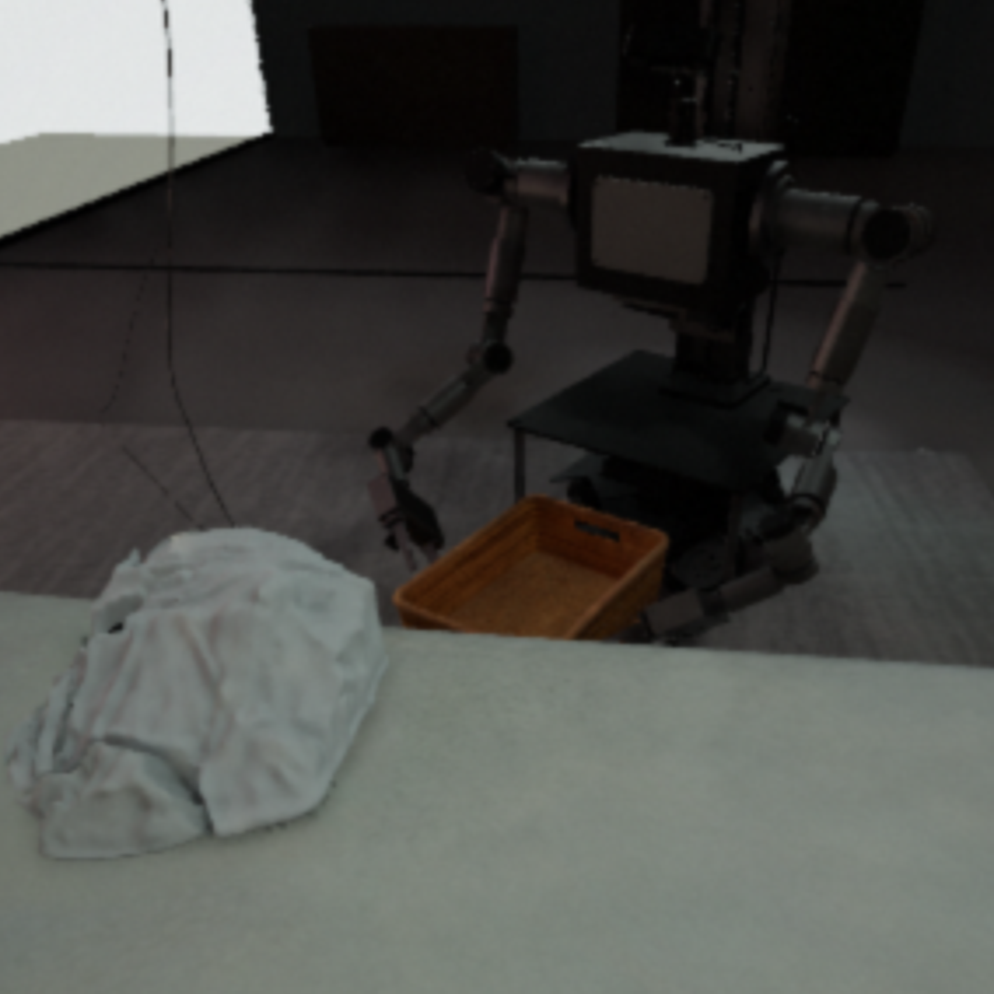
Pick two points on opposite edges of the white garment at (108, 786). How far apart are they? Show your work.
Physical size: about 9.3 cm
Edge pixels: (102, 742), (118, 857)
Size in pixels = sqrt((118 - 102)^2 + (857 - 742)^2) = 116 px
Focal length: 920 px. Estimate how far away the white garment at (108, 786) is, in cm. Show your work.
Distance from the camera = focal length * physical size / size in pixels = 920 * 9.3 / 116 = 73.8 cm
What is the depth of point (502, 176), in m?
1.649
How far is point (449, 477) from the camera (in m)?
2.306
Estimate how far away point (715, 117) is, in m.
1.633
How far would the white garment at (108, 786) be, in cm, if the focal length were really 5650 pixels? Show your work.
Distance from the camera = focal length * physical size / size in pixels = 5650 * 9.3 / 116 = 453.0 cm
